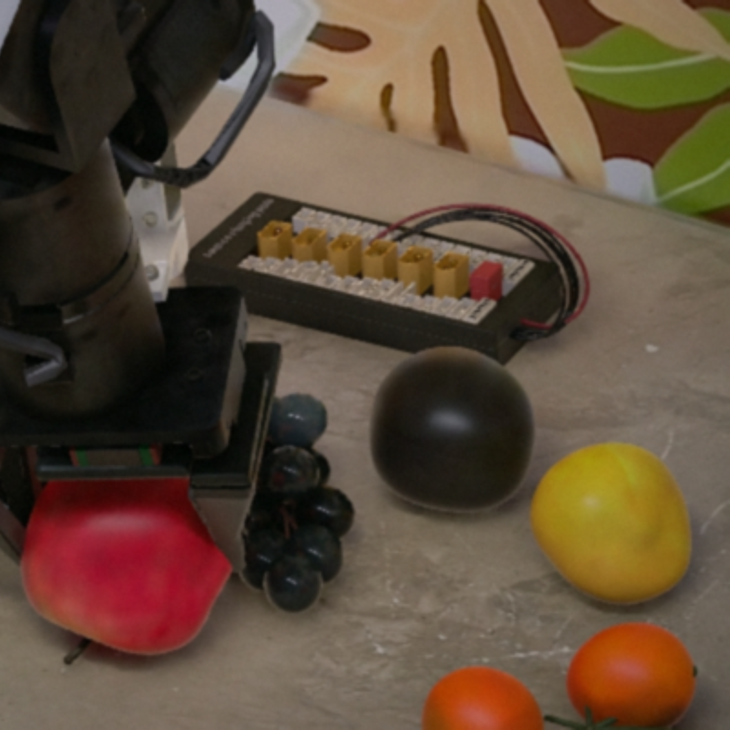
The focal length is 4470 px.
width check, the yellow fake lemon seen at (628, 524) vs 0.038 m: is it wider
(Y/N)
Y.
distance from camera to the black power board? Round it.
1.7 m.
